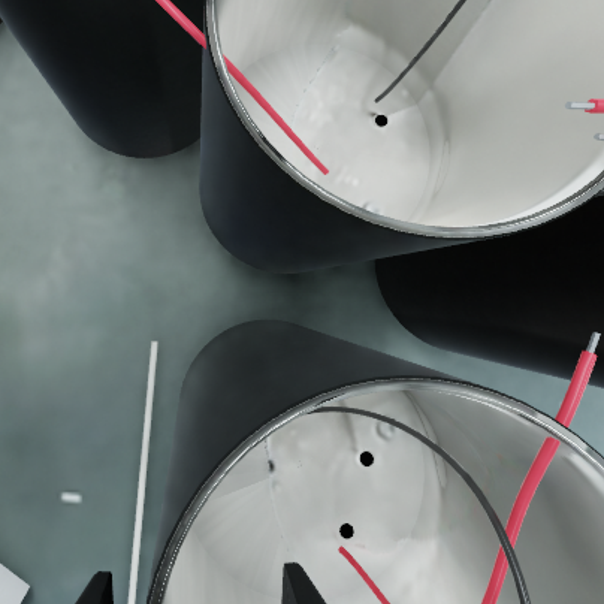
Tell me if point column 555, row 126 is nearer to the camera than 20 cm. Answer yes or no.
yes
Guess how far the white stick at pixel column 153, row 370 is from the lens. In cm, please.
22
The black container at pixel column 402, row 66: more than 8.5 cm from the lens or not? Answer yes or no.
yes
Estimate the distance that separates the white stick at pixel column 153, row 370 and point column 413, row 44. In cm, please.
19
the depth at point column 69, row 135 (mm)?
205
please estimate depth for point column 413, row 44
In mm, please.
157
